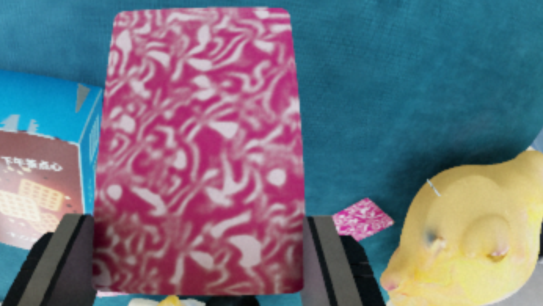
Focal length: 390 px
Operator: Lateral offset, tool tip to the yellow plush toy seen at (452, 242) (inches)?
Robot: 5.9 in to the right
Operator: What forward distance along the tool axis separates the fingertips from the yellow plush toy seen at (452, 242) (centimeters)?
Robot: 8.1 cm
